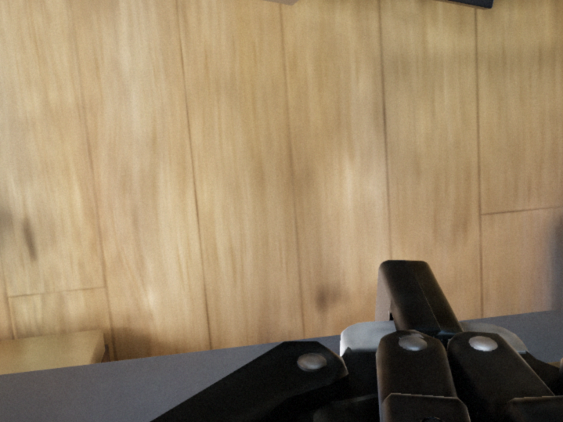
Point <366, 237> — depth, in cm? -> I'd say 100.9 cm.
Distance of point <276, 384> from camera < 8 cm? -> no
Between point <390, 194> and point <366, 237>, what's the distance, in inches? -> The distance is about 2.8 in.
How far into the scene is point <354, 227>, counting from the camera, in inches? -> 39.5 in or so.
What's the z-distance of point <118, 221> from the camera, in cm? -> 96.3 cm.
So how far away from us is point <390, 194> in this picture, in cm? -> Roughly 100.2 cm.
